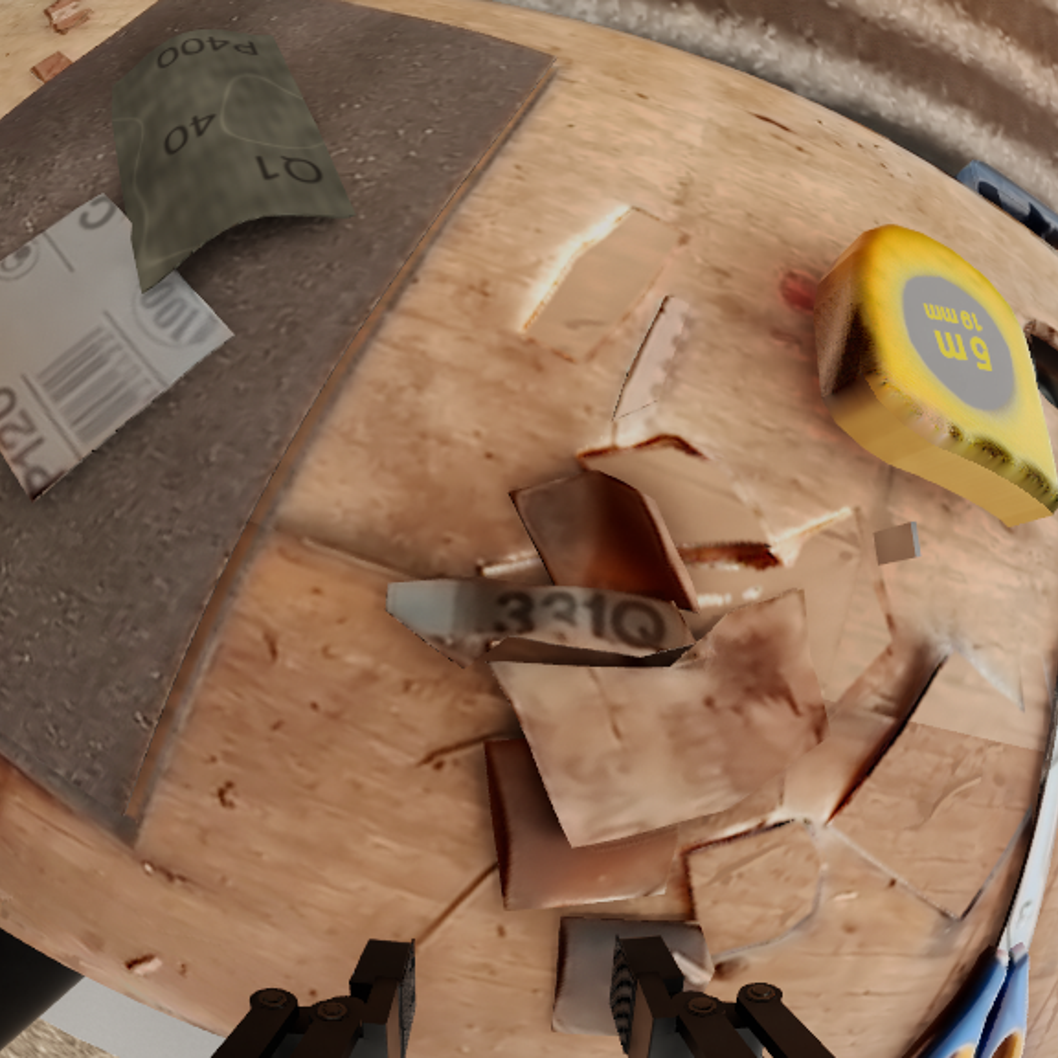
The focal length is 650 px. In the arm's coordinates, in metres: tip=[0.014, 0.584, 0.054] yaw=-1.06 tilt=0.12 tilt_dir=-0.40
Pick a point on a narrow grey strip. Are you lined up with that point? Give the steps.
Narrow grey strip: pixel (572, 621)
Spot straight below the gripper: (495, 904)
Offset right in the picture: about 0.017 m
Offset up in the picture: about 0.071 m
Picture right, in the arm's axes = (cos(yaw), sin(yaw)) = (cos(-1.06), sin(-1.06)) = (0.489, -0.872)
Picture up, in the arm's axes = (-sin(yaw), cos(yaw)) = (0.872, 0.489)
Move = offset right * picture right + offset up * picture up = 0.017 * (0.489, -0.872) + 0.071 * (0.872, 0.489) = (0.070, 0.020) m
New position = tip + move = (0.014, 0.584) + (0.070, 0.020) = (0.084, 0.604) m
Distance to move = sqrt(0.070^2 + 0.020^2) = 0.073 m
Lined up (within 0.02 m)? 0.073 >= 0.02, so no
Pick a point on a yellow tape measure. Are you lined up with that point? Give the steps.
Yellow tape measure: pixel (970, 371)
Spot straight below the gripper: (495, 904)
Offset right in the picture: about 0.124 m
Offset up in the picture: about 0.131 m
Picture right, in the arm's axes = (cos(yaw), sin(yaw)) = (cos(-1.06), sin(-1.06)) = (0.489, -0.872)
Picture up, in the arm's axes = (-sin(yaw), cos(yaw)) = (0.872, 0.489)
Move = offset right * picture right + offset up * picture up = 0.124 * (0.489, -0.872) + 0.131 * (0.872, 0.489) = (0.175, -0.044) m
New position = tip + move = (0.014, 0.584) + (0.175, -0.044) = (0.189, 0.540) m
Distance to move = sqrt(0.175^2 + (-0.044)^2) = 0.180 m
Lined up (within 0.02 m)? 0.180 >= 0.02, so no
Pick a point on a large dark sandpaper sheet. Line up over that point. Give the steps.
Large dark sandpaper sheet: pixel (10, 579)
Spot straight below the gripper: (495, 904)
Offset right in the picture: about -0.130 m
Offset up in the picture: about 0.076 m
Picture right, in the arm's axes = (cos(yaw), sin(yaw)) = (cos(-1.06), sin(-1.06)) = (0.489, -0.872)
Picture up, in the arm's axes = (-sin(yaw), cos(yaw)) = (0.872, 0.489)
Move = offset right * picture right + offset up * picture up = -0.130 * (0.489, -0.872) + 0.076 * (0.872, 0.489) = (0.003, 0.151) m
New position = tip + move = (0.014, 0.584) + (0.003, 0.151) = (0.017, 0.735) m
Distance to move = sqrt(0.003^2 + 0.151^2) = 0.151 m
Lined up before moving (within 0.02 m)? 0.151 >= 0.02, so no
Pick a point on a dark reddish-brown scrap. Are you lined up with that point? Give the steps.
Dark reddish-brown scrap: pixel (570, 526)
Spot straight below the gripper: (495, 904)
Offset right in the picture: about 0.017 m
Offset up in the picture: about 0.094 m
Picture right, in the arm's axes = (cos(yaw), sin(yaw)) = (cos(-1.06), sin(-1.06)) = (0.489, -0.872)
Picture up, in the arm's axes = (-sin(yaw), cos(yaw)) = (0.872, 0.489)
Move = offset right * picture right + offset up * picture up = 0.017 * (0.489, -0.872) + 0.094 * (0.872, 0.489) = (0.090, 0.031) m
New position = tip + move = (0.014, 0.584) + (0.090, 0.031) = (0.104, 0.615) m
Distance to move = sqrt(0.090^2 + 0.031^2) = 0.095 m
Lined up (within 0.02 m)? 0.095 >= 0.02, so no
